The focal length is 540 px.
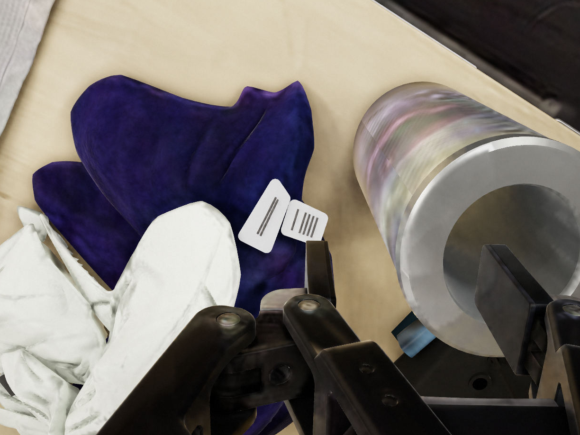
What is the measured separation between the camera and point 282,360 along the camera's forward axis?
0.400ft

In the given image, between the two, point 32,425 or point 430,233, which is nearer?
point 430,233

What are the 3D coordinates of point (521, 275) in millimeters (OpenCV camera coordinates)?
(63, 16, 147)

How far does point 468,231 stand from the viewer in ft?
1.013

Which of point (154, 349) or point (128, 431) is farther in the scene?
point (154, 349)

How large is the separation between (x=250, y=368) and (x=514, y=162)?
0.437 ft

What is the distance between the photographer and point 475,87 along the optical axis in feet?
1.118

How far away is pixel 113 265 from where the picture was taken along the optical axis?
35.3cm

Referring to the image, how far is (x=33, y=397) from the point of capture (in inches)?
13.16

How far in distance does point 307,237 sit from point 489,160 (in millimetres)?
115

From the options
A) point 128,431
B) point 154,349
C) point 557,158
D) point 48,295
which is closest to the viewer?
point 128,431

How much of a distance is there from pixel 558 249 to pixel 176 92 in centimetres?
23.5

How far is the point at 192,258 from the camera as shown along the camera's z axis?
0.961ft

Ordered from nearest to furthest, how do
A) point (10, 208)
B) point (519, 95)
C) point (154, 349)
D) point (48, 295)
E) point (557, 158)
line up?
1. point (557, 158)
2. point (154, 349)
3. point (48, 295)
4. point (10, 208)
5. point (519, 95)

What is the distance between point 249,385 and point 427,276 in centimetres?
11.4

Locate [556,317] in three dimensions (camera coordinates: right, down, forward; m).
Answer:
(0.060, 0.023, 0.123)

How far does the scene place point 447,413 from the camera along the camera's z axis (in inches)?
3.81

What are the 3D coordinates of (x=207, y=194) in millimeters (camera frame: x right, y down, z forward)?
(-46, -13, 302)

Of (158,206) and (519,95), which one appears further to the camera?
(519,95)

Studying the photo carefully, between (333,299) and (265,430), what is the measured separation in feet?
0.816

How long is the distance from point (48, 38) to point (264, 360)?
288mm

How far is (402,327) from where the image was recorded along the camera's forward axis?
0.399 m

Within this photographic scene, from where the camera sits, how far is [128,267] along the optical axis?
1.080 ft
